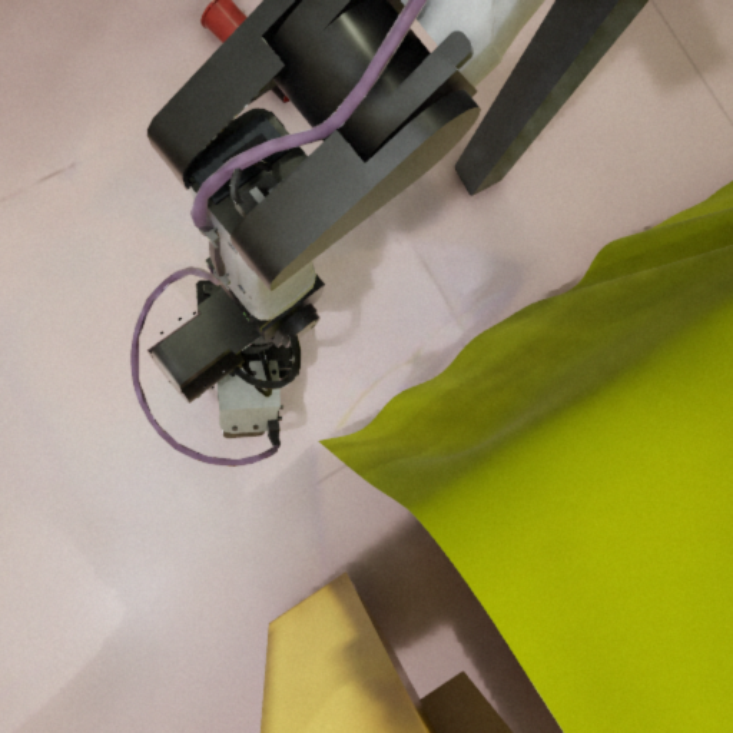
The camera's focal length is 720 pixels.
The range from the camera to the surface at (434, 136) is 305 millimetres.
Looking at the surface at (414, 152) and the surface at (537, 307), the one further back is the surface at (537, 307).
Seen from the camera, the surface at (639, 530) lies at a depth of 315 millimetres.
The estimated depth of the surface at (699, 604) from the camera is 309 millimetres.
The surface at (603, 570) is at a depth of 313 millimetres.
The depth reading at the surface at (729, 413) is 323 millimetres.
